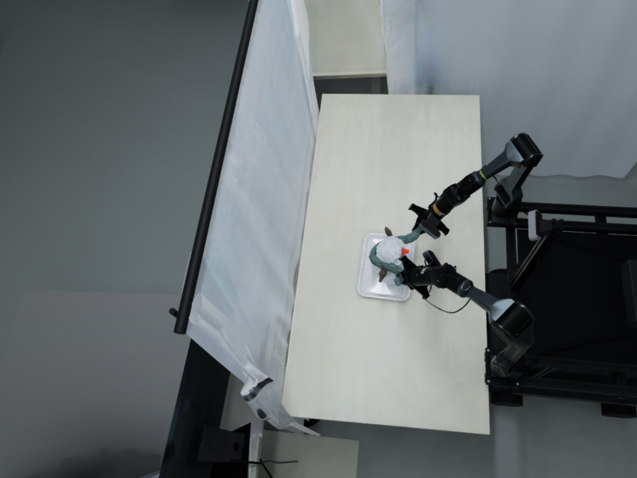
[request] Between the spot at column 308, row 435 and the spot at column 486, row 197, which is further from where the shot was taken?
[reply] the spot at column 486, row 197
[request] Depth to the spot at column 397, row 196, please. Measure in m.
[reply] 2.03 m
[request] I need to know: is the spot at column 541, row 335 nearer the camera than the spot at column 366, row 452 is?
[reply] yes
